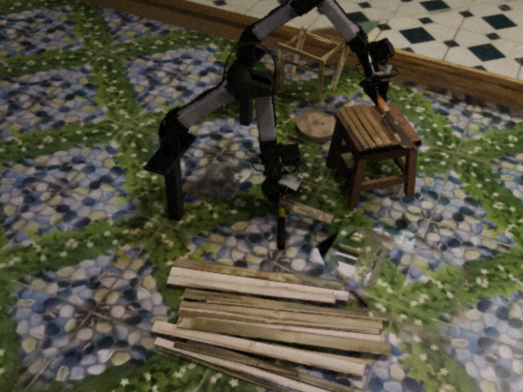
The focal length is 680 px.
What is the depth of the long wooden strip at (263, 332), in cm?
203.1
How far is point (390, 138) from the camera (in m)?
2.43
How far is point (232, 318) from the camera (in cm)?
209.7
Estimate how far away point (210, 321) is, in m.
2.07
